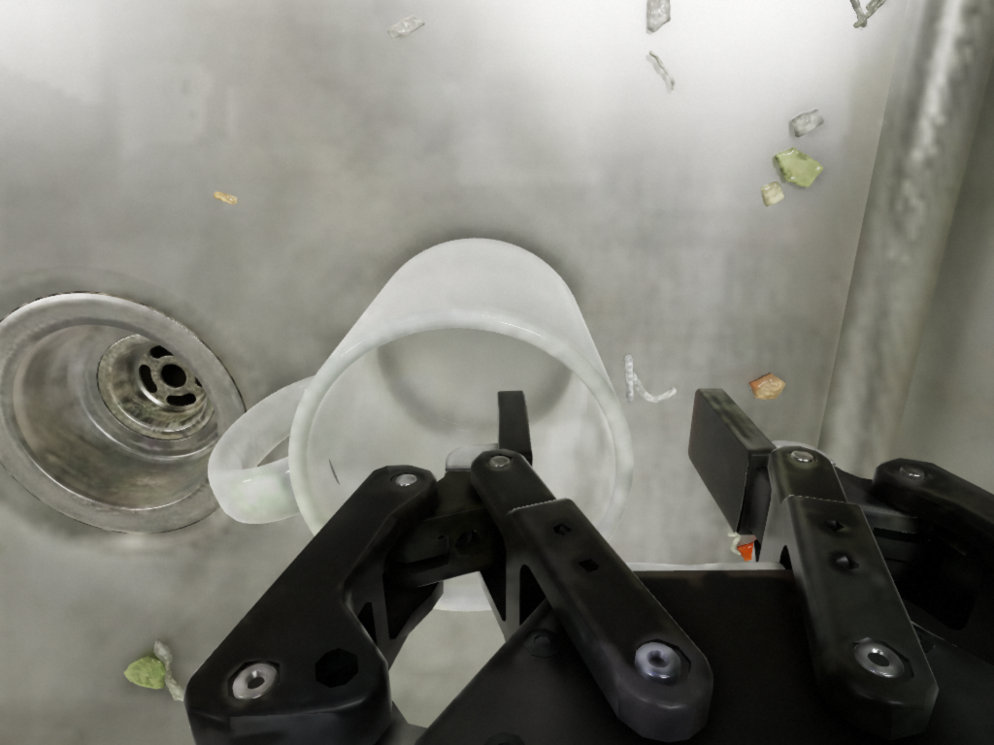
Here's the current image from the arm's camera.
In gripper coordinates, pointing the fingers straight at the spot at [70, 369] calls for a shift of 23 centimeters to the left and 3 centimeters down.
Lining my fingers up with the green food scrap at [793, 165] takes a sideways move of 7 centimeters to the right.
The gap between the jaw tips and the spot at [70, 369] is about 26 centimeters.
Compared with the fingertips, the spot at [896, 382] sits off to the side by 12 centimeters to the right.
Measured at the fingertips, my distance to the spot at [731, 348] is 10 centimeters.
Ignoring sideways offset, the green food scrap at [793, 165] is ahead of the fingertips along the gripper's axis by 7 centimeters.
